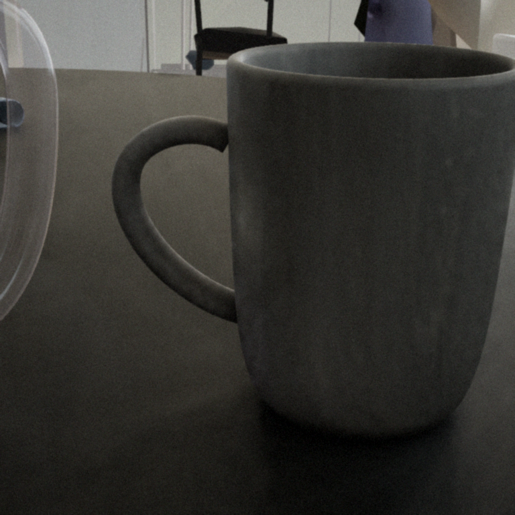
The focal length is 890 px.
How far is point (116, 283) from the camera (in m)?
0.39
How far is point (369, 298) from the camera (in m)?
0.24
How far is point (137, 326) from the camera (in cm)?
34.7
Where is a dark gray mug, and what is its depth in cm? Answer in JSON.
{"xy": [330, 170], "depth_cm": 23.1}
